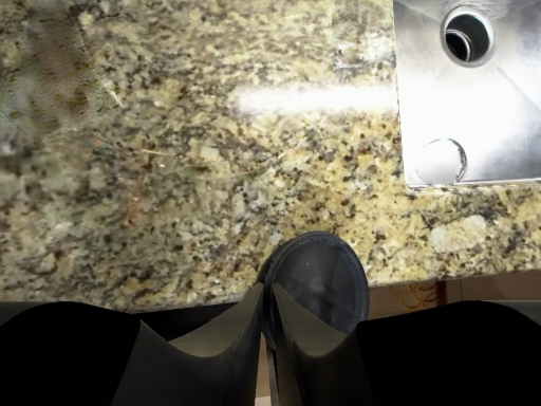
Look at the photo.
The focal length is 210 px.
30 cm — is the surface at (460, 29) closer than that to the camera? nope
Which is at a greater distance from the camera, the surface at (423, 61) or the surface at (174, 288)? The surface at (423, 61).
what depth is the surface at (124, 126) at It's 19.0 cm away.
